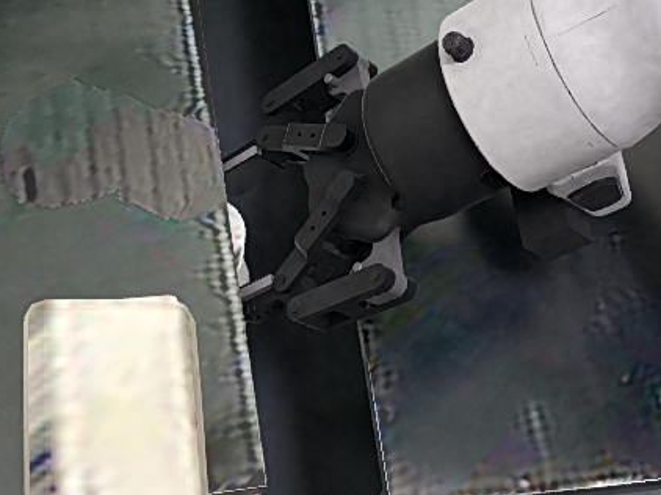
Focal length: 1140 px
Query: Depth reading at the spot at pixel (268, 138)?
Result: 59.0 centimetres
Query: How far is the spot at pixel (27, 317) to the spot at pixel (465, 292)?
Result: 33.0 centimetres
Query: Find the depth of the spot at pixel (27, 317).
Result: 29.1 centimetres
